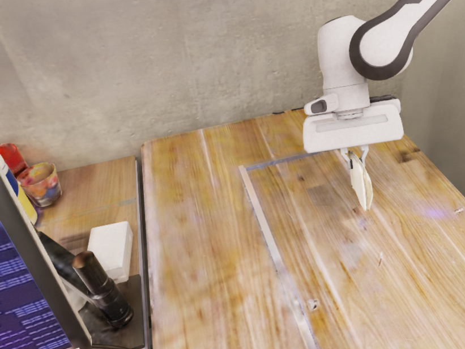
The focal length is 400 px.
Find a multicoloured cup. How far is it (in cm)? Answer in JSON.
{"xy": [34, 179], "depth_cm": 105.7}
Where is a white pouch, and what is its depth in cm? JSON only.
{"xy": [366, 198], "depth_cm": 70.3}
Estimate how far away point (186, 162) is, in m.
1.101
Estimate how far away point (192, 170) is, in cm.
107.3
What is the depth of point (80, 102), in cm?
106.4
